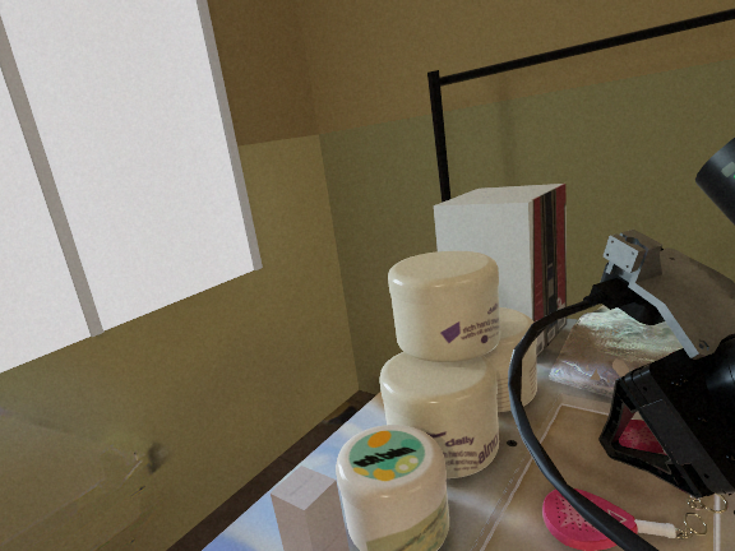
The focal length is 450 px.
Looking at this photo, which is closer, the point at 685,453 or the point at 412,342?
the point at 685,453

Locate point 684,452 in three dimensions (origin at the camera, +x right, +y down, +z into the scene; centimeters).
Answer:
(15.8, 8.8, 23.9)

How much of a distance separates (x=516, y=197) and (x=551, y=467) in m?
0.355

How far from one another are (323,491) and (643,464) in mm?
207

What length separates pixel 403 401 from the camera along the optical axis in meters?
0.335

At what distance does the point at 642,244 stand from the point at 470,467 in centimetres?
19.4

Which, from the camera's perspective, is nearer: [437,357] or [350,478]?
[350,478]

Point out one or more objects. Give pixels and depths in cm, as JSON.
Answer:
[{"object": "small white jar", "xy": [410, 499], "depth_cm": 26.4}, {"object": "white tub", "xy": [454, 302], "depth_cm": 35.0}, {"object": "tall grey box", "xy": [303, 509], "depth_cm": 22.7}, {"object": "product boxes", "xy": [551, 251], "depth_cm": 50.5}]

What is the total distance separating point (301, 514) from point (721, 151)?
26.2 centimetres

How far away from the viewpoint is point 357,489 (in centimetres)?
27.1

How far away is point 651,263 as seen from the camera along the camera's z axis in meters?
0.271

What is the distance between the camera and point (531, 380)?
41.9 centimetres

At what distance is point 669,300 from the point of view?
263mm

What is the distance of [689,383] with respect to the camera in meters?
0.245

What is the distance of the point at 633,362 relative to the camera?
18.00 inches

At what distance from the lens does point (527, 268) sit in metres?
0.465

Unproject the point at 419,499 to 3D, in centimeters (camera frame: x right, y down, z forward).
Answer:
(3.0, 13.1, 26.6)

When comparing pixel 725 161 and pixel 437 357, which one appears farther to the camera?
pixel 437 357
